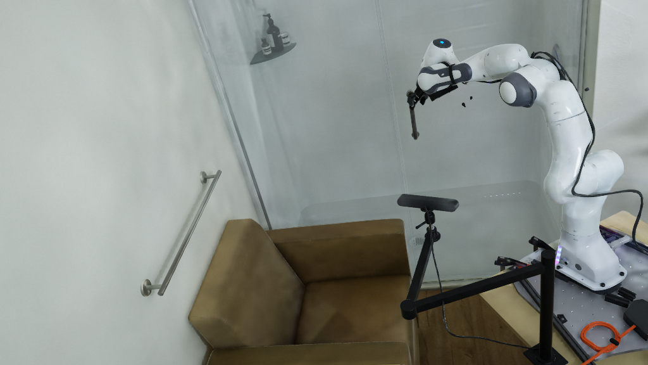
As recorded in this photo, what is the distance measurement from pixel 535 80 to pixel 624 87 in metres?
0.680

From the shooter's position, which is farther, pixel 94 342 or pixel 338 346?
pixel 338 346

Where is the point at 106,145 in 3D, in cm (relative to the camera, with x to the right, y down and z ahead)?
(-62.0, -10.6, 149.9)

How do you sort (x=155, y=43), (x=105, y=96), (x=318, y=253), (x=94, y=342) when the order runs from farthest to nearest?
(x=318, y=253) > (x=155, y=43) > (x=105, y=96) > (x=94, y=342)

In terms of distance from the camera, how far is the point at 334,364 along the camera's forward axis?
1.743 m

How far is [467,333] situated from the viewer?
260.5 centimetres

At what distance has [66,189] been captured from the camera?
1.312 m

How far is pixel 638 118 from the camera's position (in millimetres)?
2068

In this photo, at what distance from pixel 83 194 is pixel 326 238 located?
1145mm

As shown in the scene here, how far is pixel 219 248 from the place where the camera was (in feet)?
6.997

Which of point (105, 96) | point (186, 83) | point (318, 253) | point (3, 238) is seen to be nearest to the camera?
point (3, 238)

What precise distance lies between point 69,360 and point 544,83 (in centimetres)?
148.8

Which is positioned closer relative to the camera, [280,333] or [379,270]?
[280,333]

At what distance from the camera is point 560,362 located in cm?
152.8

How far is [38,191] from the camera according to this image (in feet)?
3.995

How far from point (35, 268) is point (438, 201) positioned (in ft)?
3.341

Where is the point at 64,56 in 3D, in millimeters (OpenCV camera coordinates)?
(-673, -327, 1362)

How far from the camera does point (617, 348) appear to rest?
1.517m

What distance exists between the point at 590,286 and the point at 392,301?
816mm

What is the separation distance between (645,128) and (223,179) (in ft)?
5.746

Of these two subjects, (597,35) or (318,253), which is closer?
(597,35)

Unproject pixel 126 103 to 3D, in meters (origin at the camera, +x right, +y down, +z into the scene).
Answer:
(-0.611, -0.244, 1.628)

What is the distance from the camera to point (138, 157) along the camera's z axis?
1.657 meters
